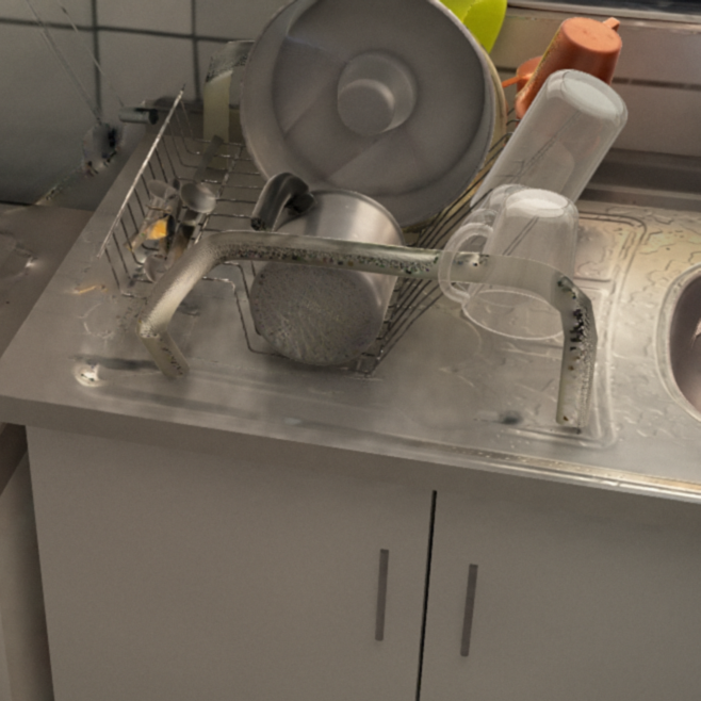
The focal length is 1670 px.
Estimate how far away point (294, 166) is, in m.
1.61
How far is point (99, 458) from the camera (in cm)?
154.1
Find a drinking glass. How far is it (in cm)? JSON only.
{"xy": [560, 118], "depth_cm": 142.8}
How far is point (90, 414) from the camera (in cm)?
146.7
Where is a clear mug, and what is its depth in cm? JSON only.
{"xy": [509, 294], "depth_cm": 134.3}
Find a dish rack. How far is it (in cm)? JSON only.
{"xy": [409, 264], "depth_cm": 137.1}
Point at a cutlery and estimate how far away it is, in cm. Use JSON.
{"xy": [197, 194], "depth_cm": 159.9}
